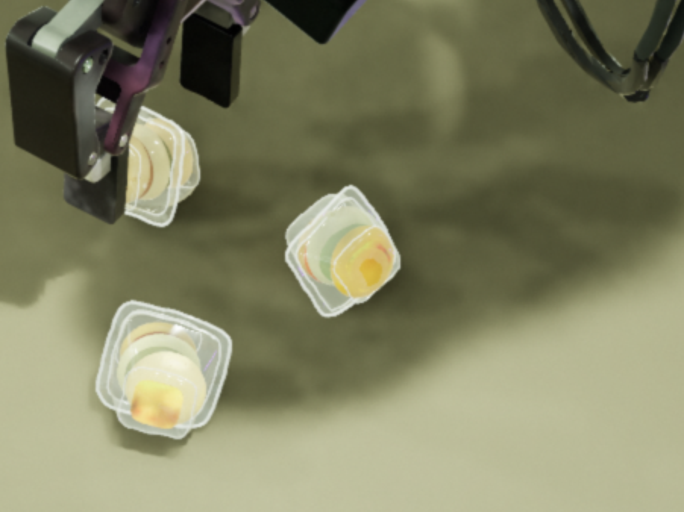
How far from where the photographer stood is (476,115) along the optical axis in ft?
4.272

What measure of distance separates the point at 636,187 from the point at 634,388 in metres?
0.095

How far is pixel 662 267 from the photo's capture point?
4.131 feet

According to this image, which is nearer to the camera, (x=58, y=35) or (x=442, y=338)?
(x=58, y=35)

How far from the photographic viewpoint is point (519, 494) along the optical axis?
1186mm

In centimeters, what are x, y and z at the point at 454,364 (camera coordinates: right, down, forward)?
(3.9, 3.7, 122.2)

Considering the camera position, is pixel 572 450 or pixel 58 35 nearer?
pixel 58 35

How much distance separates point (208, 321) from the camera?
1226 millimetres

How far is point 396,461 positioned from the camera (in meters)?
1.192

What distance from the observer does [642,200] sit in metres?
1.280

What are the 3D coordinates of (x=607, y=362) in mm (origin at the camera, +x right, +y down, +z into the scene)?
(92, 37, 1228)

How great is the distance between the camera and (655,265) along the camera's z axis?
126.0cm

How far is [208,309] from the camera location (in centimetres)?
123.0

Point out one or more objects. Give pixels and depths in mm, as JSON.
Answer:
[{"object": "packaged food", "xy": [138, 368], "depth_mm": 1167}]

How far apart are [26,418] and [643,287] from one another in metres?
0.225

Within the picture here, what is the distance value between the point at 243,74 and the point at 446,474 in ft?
0.644

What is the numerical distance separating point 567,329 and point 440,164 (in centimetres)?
8.7

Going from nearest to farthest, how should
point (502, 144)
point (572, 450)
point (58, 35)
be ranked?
point (58, 35)
point (572, 450)
point (502, 144)
